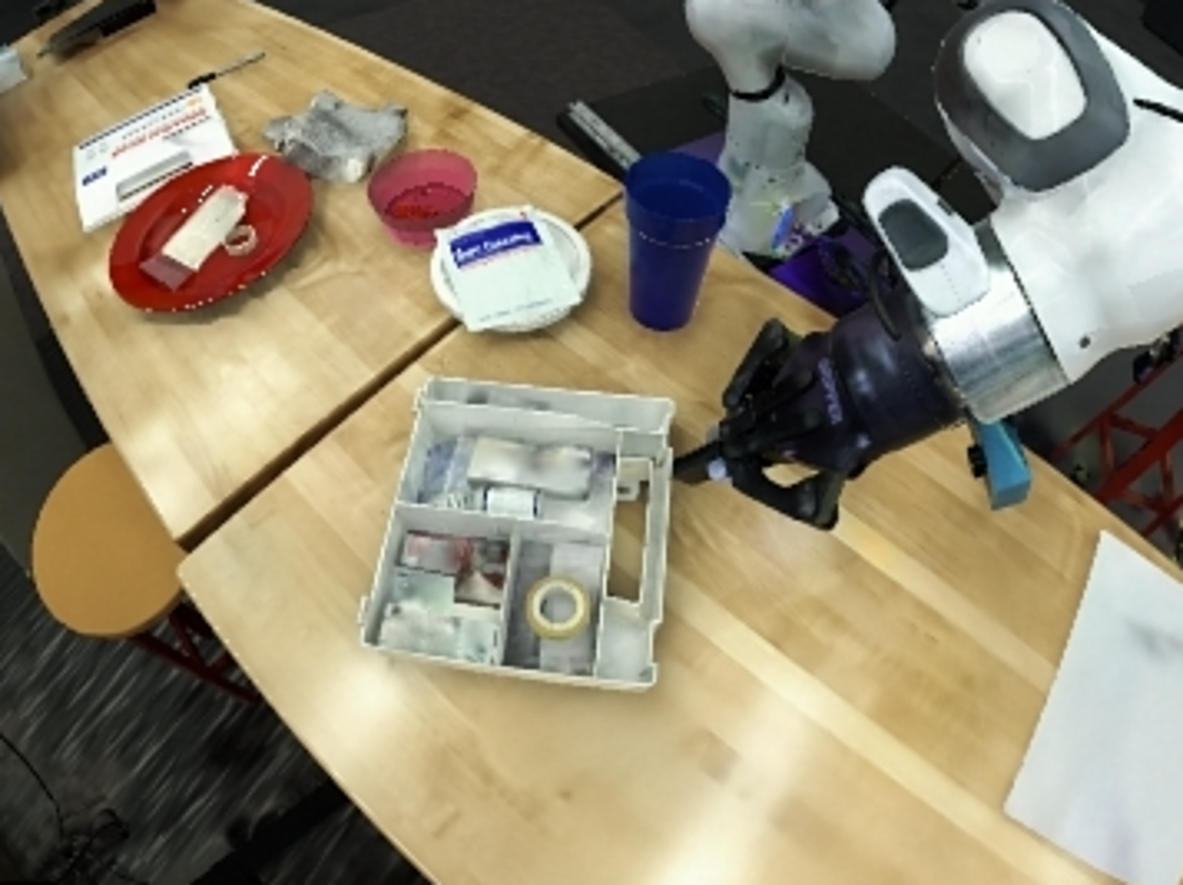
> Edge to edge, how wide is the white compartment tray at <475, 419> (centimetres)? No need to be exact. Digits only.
21
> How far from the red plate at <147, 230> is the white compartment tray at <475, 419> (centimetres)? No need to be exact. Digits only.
50
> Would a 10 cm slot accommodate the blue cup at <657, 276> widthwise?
yep
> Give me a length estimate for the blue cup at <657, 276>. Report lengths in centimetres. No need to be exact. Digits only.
16
